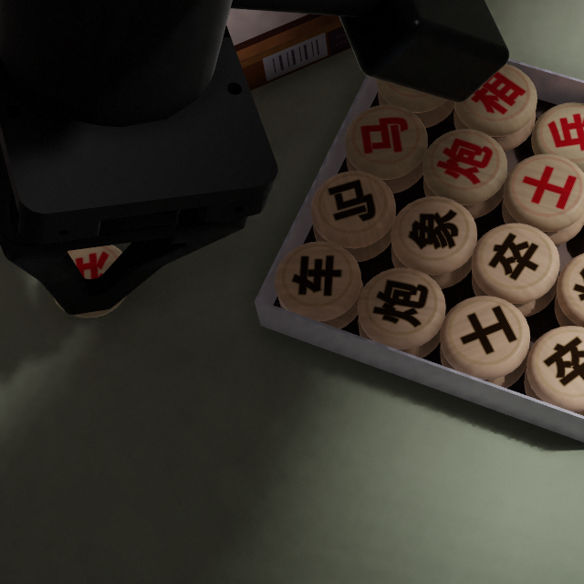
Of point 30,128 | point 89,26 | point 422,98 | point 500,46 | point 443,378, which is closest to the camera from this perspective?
point 89,26

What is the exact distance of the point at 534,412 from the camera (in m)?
0.433

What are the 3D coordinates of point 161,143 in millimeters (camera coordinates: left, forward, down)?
(32, 364, -37)

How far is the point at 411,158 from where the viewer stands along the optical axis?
46.8 centimetres

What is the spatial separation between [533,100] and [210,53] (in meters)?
0.148

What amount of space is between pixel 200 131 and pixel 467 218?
11.7cm

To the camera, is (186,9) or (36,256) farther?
(36,256)

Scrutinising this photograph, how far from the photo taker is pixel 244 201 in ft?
1.205

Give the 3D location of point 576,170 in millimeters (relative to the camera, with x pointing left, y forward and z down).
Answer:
(-89, 459, -38)

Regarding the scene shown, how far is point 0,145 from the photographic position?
375 mm

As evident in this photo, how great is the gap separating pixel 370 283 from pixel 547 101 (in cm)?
9.6

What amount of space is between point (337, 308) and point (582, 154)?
0.096 metres

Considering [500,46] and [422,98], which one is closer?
[500,46]

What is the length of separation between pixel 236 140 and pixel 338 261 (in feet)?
0.301

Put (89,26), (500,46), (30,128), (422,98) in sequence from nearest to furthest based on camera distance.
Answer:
(89,26) → (30,128) → (500,46) → (422,98)

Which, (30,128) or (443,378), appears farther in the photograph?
(443,378)

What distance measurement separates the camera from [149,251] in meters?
0.421

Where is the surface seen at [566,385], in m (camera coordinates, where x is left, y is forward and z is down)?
(-0.080, 0.427, 0.027)

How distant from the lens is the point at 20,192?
13.70 inches

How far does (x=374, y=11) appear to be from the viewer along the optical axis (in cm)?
38.9

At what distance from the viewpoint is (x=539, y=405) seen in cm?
42.7

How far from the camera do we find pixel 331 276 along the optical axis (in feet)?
1.477

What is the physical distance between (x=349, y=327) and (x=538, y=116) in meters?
0.099
